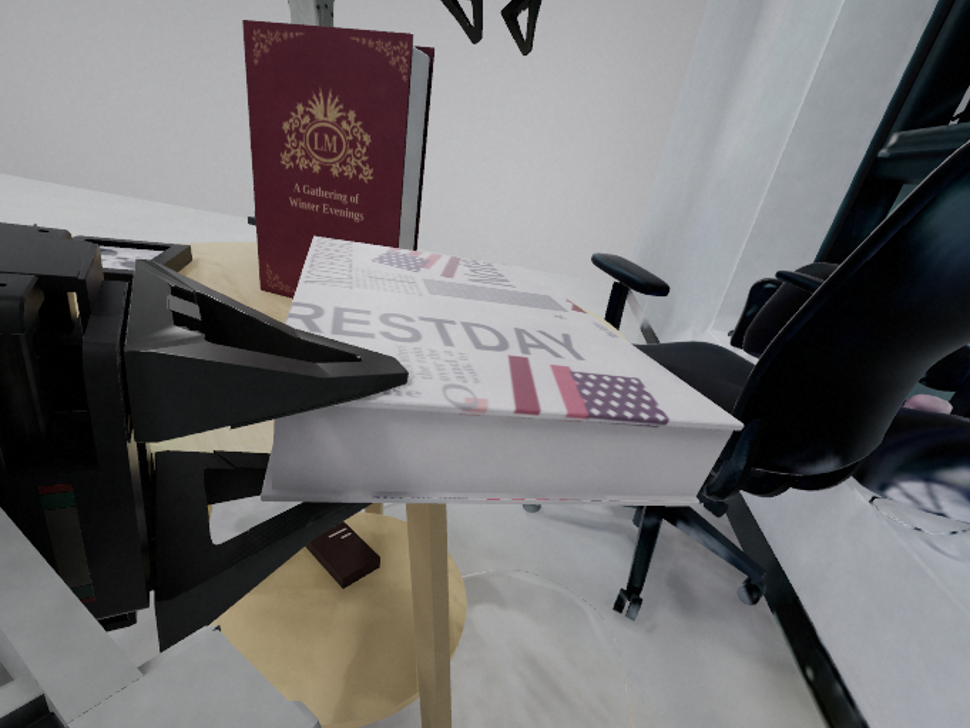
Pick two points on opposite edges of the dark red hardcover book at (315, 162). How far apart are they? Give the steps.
True size ~ 16.0 cm
Edges: (252, 157), (424, 171)
Size in pixels = sqrt((424 - 252)**2 + (171 - 157)**2) = 173 px
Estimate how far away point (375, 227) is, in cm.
41.4
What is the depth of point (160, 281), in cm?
12.4
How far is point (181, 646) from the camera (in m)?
0.07
